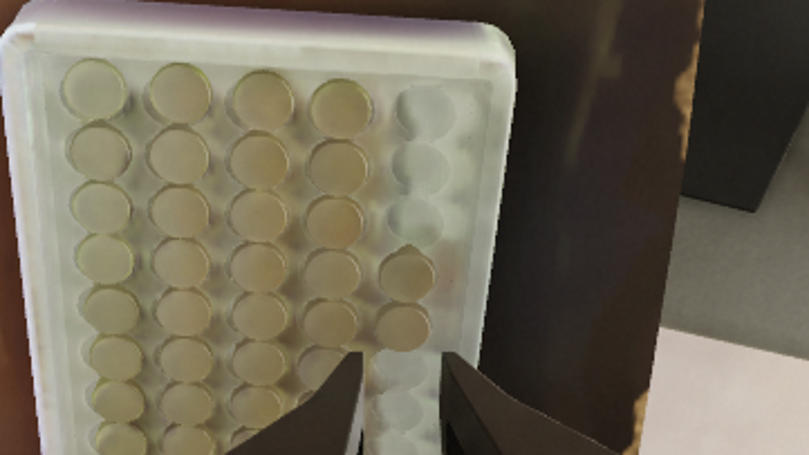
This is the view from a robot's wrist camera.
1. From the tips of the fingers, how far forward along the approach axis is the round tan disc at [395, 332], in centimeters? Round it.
Projected onto the approach axis, the distance from the fingertips to the round tan disc at [395, 332] comes to 1 cm.
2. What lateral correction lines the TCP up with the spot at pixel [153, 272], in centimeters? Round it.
In the left-right direction, the spot at pixel [153, 272] is displaced from the claw by 5 cm left.
